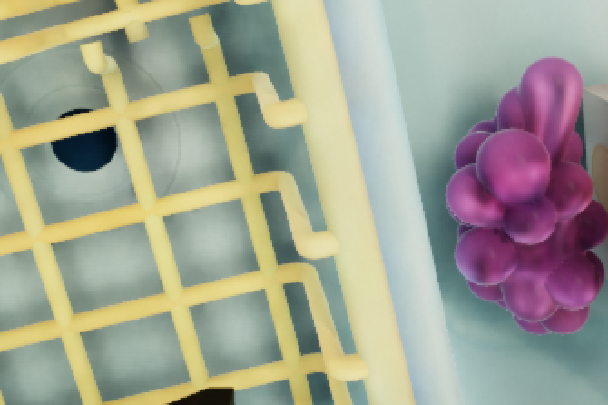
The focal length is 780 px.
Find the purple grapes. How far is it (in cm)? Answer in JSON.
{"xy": [525, 202], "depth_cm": 16.6}
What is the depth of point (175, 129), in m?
0.20
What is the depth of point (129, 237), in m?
0.20
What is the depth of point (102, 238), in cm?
20.1
